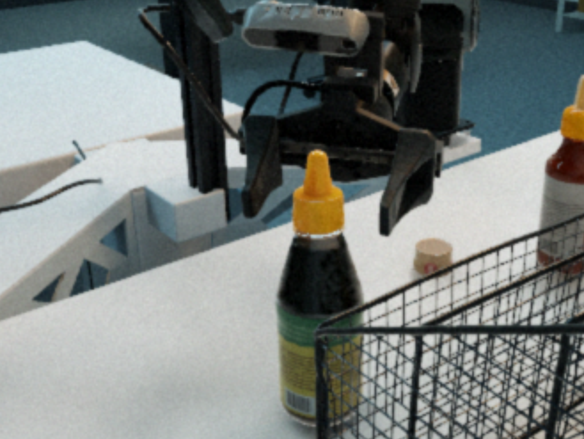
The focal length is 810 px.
> Determine the distance from the surface at <403, 247> to the surface at <496, 157>.
26.2 centimeters
> I'd like the distance from the camera to the surface at <247, 185>.
51.0 centimeters
> From this vantage point, how far off is the surface at <197, 285>?
69.8 centimeters
> Length of the straight line joining the surface at <87, 61> and the surface at <247, 185>?
90.5 centimeters
> I need the actual distance from the surface at <39, 66> to the surface at <197, 285>, not the on-screen one.
74.7 centimeters
> between the surface at <380, 258> and the surface at <39, 66> which is further from camera
The surface at <39, 66>
> Depth of the surface at <87, 61> from the viewer?
133.0 centimeters
